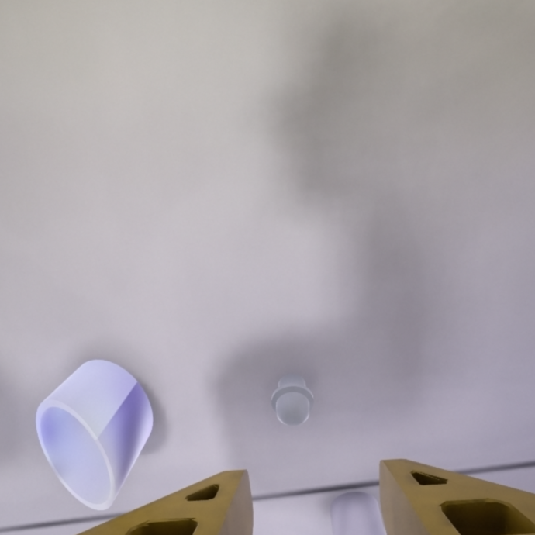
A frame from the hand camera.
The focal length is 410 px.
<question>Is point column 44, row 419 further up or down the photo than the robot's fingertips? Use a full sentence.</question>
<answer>In the photo, point column 44, row 419 appears further up.</answer>
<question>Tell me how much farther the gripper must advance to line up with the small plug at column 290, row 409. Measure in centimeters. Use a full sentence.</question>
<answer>Looking down the gripper's axis, the fingertips are behind the small plug at column 290, row 409 by 1.4 centimetres.</answer>
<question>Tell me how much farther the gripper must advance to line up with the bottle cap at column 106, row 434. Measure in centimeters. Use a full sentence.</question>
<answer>Looking down the gripper's axis, the fingertips are behind the bottle cap at column 106, row 434 by 0.8 centimetres.</answer>
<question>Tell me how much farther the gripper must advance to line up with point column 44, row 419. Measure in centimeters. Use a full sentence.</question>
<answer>Looking down the gripper's axis, the fingertips are behind point column 44, row 419 by 1.3 centimetres.</answer>
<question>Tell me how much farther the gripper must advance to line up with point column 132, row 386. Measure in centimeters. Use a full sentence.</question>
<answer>Looking down the gripper's axis, the fingertips are behind point column 132, row 386 by 2.3 centimetres.</answer>
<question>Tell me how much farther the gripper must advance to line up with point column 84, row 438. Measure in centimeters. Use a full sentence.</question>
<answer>Looking down the gripper's axis, the fingertips are behind point column 84, row 438 by 2.3 centimetres.</answer>
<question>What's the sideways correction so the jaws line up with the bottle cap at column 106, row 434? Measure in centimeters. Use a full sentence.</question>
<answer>The left-right offset of the bottle cap at column 106, row 434 with respect to the end effector is 4.8 centimetres to the left.</answer>
